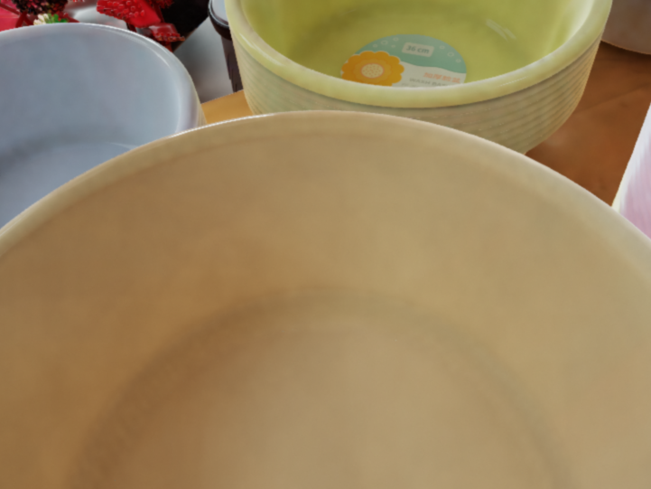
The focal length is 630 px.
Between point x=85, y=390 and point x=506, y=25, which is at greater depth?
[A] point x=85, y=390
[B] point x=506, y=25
B
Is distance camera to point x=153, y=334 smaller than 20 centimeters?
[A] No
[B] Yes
A
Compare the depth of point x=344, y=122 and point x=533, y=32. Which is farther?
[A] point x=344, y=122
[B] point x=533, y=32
B
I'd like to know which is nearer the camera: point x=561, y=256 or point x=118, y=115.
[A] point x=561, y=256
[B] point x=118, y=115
A
